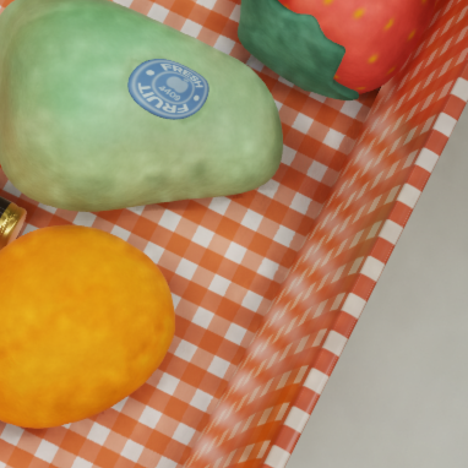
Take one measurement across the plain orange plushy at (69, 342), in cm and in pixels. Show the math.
Real span ≈ 5.1 cm
Opposite edges: (41, 228), (88, 417)
Span in the image = √((88 − 41)² + (417 − 228)²) = 195 px
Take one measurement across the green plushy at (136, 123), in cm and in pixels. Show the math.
Real span ≈ 5.3 cm
Opposite edges: (124, 6), (145, 204)
Span in the image = √((145 − 124)² + (204 − 6)²) = 199 px
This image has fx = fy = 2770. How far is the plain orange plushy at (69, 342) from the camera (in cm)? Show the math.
Depth = focal length × real span / span in the image = 2770 × 5.1 / 195 = 72.4 cm
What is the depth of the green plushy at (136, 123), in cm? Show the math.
Depth = focal length × real span / span in the image = 2770 × 5.3 / 199 = 73.8 cm
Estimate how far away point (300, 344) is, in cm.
67.1
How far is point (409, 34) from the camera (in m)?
0.747
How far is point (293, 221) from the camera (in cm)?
76.2
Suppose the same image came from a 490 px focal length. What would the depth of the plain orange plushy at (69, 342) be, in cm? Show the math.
Depth = focal length × real span / span in the image = 490 × 5.1 / 195 = 12.8 cm
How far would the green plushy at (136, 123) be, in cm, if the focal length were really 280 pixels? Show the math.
Depth = focal length × real span / span in the image = 280 × 5.3 / 199 = 7.5 cm
